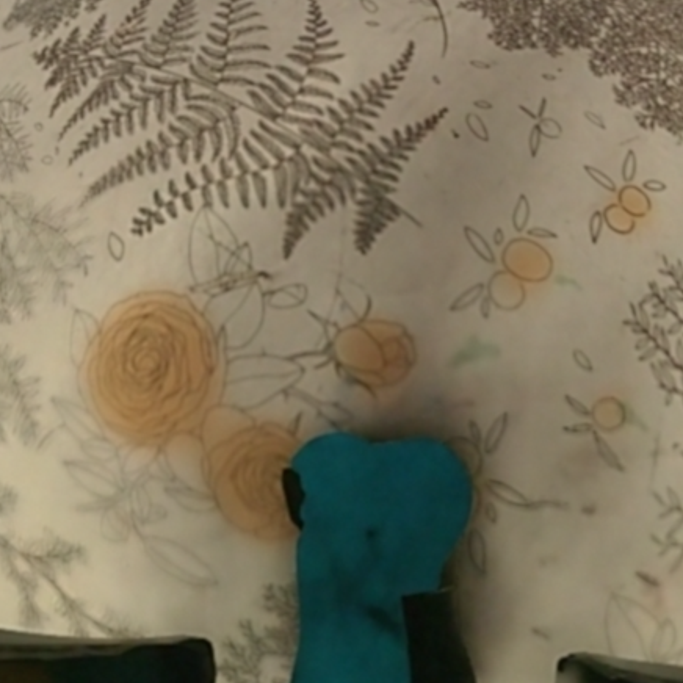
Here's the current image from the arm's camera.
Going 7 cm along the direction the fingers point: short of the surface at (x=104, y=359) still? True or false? false
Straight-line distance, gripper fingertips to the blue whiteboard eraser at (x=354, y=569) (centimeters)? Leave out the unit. 1.6
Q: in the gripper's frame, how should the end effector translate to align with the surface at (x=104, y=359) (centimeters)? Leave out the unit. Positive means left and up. [7.3, 3.7]
